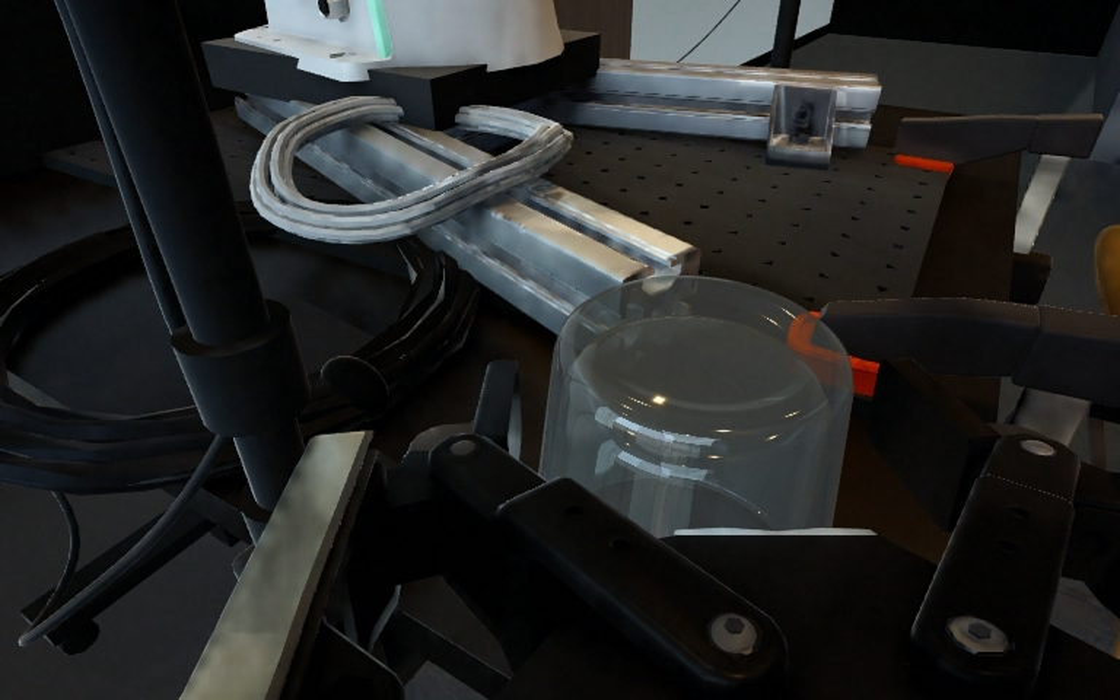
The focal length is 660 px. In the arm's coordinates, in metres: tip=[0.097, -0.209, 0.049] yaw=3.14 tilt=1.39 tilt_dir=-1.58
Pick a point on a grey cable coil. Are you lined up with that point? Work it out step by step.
Grey cable coil: at (321, 118)
Spot straight below the gripper: (669, 513)
Error right in the picture ~ -0.155 m
Error up in the picture ~ 0.208 m
Picture right, in the arm's axes = (cos(yaw), sin(yaw)) = (cos(3.14), sin(3.14)) = (-1.000, 0.002)
Picture up, in the arm's axes = (-sin(yaw), cos(yaw)) = (-0.002, -1.000)
Move = error right * picture right + error up * picture up = -0.155 * (-1.000, 0.002) + 0.208 * (-0.002, -1.000) = (0.155, -0.208) m
Target = tip + move = (0.097, -0.209) + (0.155, -0.208) = (0.252, -0.417) m
Length of the move = sqrt(0.155**2 + (-0.208)**2) = 0.259 m
Lined up (within 0.02 m)? 0.259 >= 0.02, so no
